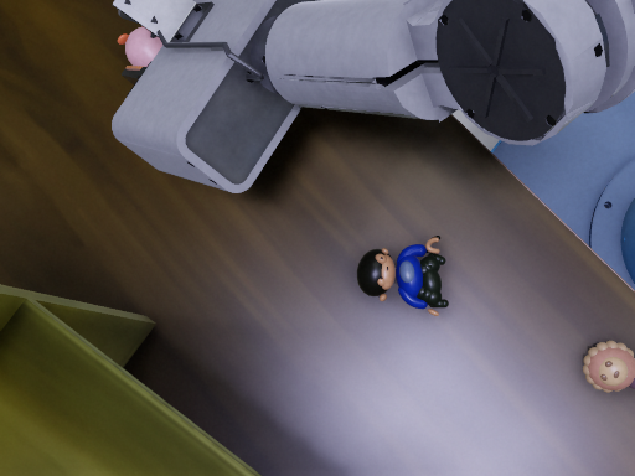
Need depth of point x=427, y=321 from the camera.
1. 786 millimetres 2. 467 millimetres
2. 467 millimetres
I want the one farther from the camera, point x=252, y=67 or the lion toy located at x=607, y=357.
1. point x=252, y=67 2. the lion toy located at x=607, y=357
2. the lion toy located at x=607, y=357
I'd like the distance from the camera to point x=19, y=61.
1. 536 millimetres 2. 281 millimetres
1. 536 millimetres
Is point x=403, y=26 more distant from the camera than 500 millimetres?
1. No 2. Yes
1. No
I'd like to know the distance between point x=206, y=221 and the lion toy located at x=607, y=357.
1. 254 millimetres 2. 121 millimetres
1. 254 millimetres
